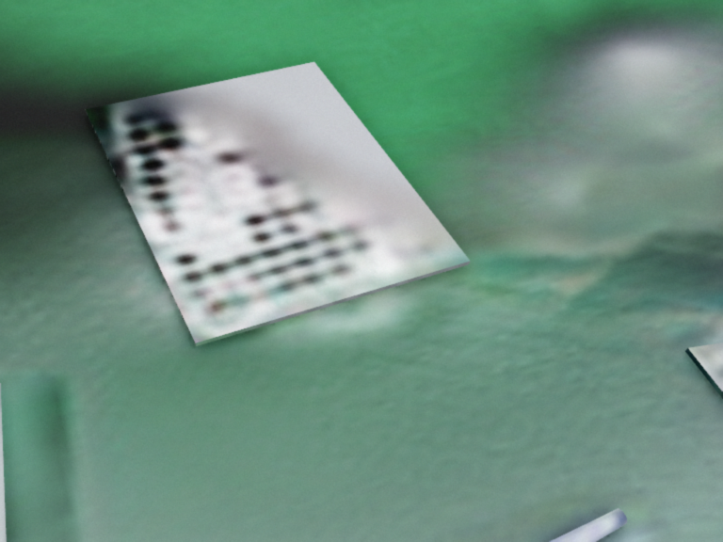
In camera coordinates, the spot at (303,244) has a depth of four hundred five millimetres.
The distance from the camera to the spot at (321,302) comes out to three hundred ninety-three millimetres.
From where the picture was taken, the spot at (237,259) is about three hundred ninety-nine millimetres away.
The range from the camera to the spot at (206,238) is four hundred two millimetres.
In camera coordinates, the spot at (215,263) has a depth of three hundred ninety-seven millimetres.
